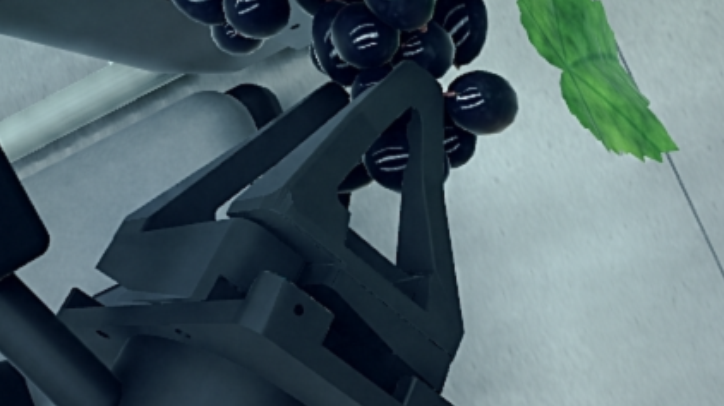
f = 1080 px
Does the spot at pixel x=139, y=29 appear deeper in the image than the spot at pixel x=19, y=163? Reply YES or NO. Answer: NO
what is distance of the spot at pixel x=91, y=288 to the camera Answer: Its depth is about 99.9 centimeters.
Find the depth of the spot at pixel x=306, y=108. Answer: About 32.1 centimeters from the camera.
Based on this photo, what's the distance between the spot at pixel x=368, y=324 and the spot at pixel x=139, y=29? Answer: The distance is about 66.2 centimeters.
Report the point-to-point distance between the spot at pixel x=309, y=400 and the spot at pixel x=91, y=288. Answer: That's roughly 78.3 centimeters.
